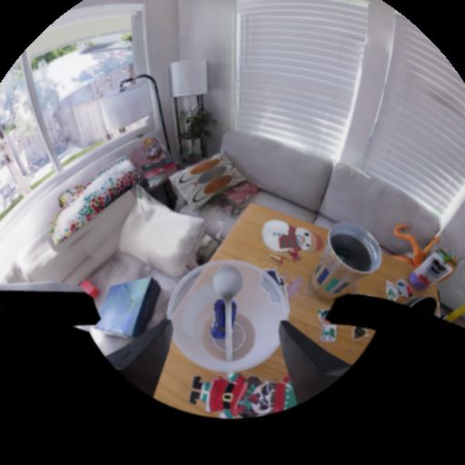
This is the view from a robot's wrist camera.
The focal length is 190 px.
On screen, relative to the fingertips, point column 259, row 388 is lower.
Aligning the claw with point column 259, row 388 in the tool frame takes 2 inches to the right and 7 inches down.
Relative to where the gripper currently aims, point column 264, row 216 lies 3 inches to the right and 1 inch up.
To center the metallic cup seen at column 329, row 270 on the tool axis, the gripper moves 6 inches to the right and 1 inch down.
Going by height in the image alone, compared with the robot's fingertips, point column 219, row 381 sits lower.
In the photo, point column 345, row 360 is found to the right of the gripper.
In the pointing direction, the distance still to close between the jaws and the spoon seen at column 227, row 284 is 4 inches.
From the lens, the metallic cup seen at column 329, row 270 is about 10 inches away.
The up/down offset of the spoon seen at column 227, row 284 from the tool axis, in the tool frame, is 1 inch down.
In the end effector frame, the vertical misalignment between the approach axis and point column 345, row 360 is 7 inches down.
